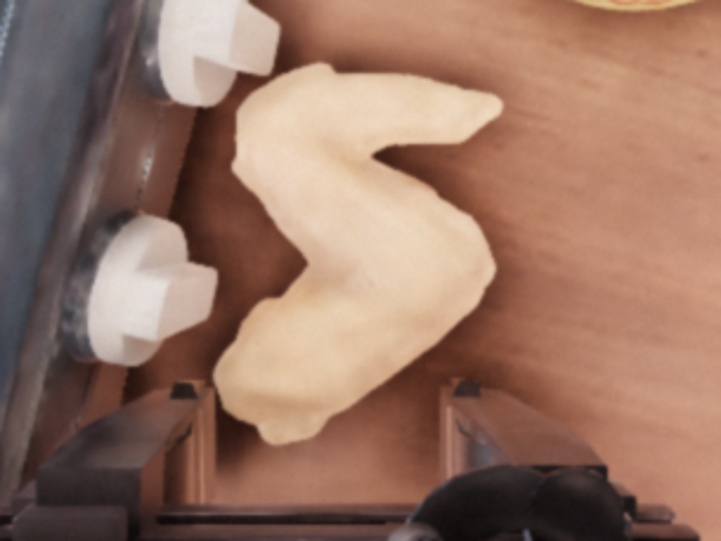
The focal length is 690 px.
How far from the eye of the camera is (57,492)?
0.302 ft

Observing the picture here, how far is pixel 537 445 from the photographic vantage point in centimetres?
10.1

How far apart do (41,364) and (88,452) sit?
21mm

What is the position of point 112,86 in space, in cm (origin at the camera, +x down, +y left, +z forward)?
(-2.9, 3.9, 10.5)

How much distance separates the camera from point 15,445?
0.11 m

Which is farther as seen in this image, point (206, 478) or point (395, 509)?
point (206, 478)

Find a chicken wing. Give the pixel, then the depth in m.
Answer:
(336, 322), 0.122 m

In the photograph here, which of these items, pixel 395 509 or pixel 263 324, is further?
pixel 263 324

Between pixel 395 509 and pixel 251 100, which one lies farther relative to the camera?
pixel 251 100

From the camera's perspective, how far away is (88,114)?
4.16 inches

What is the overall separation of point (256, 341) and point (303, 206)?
0.03m

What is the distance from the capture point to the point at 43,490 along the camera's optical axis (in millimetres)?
92

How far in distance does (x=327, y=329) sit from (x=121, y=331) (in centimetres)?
3.4

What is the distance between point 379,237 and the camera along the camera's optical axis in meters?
0.12

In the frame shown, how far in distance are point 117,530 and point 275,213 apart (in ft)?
0.21

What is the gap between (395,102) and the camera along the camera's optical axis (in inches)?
4.70

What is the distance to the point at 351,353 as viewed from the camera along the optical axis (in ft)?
0.40

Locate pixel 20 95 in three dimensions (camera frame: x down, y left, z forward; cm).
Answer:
(-2.6, 5.0, 9.9)
